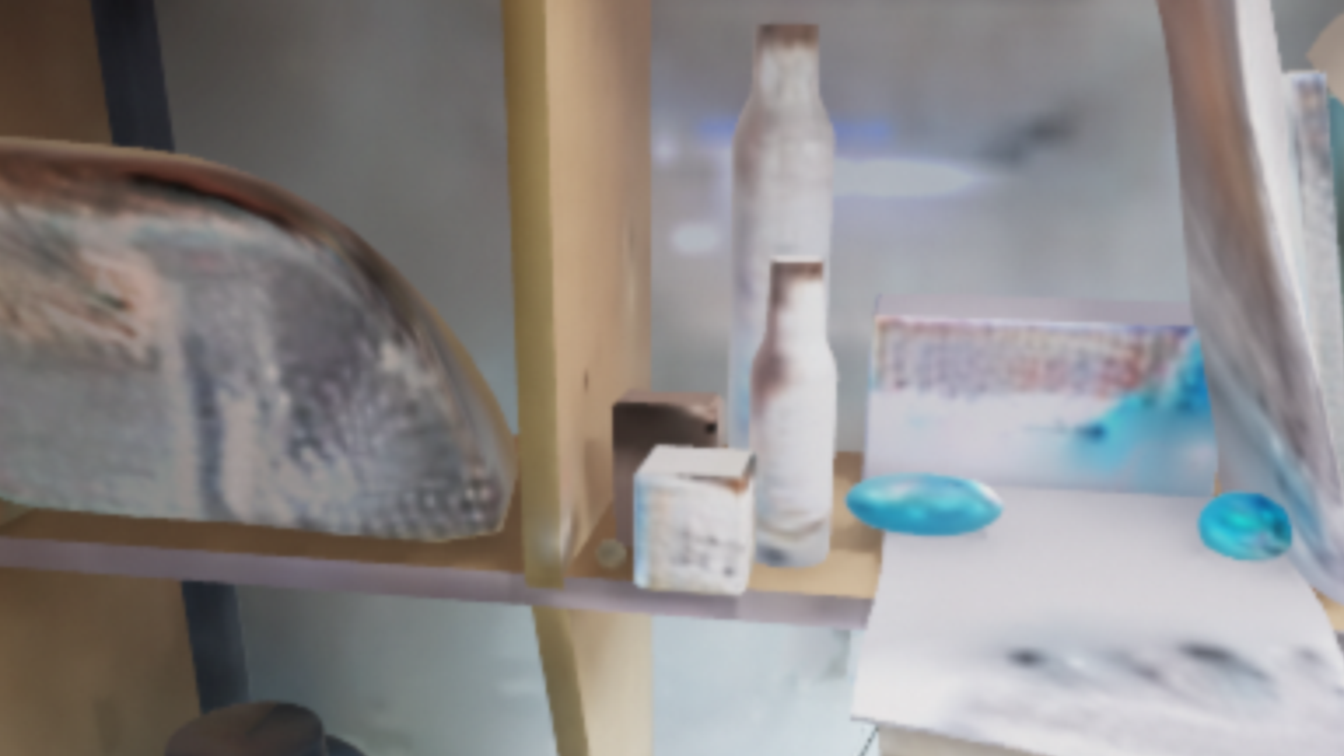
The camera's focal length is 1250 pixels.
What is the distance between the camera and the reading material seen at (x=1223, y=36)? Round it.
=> about 55 centimetres
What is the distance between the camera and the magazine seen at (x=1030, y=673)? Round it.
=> about 55 centimetres
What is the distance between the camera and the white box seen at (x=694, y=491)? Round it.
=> about 60 centimetres
